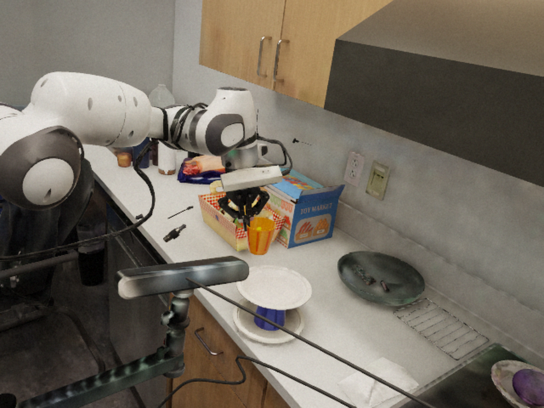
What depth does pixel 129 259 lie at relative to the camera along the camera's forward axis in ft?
5.229

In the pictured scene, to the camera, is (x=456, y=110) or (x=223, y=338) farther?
(x=223, y=338)

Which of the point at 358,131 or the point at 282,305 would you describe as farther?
the point at 358,131

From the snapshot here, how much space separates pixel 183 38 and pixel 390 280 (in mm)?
1767

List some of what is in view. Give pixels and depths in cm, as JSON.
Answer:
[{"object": "paper plate", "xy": [264, 283], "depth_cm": 106.9}, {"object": "orange plastic cup", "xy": [263, 240], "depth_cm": 110.7}, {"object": "dark round pan", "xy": [397, 269], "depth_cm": 137.8}]

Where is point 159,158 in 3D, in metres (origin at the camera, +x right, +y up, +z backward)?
(-0.480, 0.194, -1.871)

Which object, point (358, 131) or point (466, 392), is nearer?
point (466, 392)

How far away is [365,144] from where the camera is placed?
4.834 ft

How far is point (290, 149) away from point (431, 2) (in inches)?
44.27

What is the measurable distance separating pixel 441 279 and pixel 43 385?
1678 millimetres

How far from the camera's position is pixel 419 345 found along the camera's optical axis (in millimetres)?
1077

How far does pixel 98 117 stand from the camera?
2.145 ft

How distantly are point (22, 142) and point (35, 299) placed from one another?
130.7 cm

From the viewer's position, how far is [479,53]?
540 mm

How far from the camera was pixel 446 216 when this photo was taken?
1.268m

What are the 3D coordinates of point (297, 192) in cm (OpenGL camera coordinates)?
(8.4, 3.7, -142.6)

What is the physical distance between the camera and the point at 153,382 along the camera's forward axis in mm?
1582

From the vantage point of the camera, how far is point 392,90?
24.67 inches
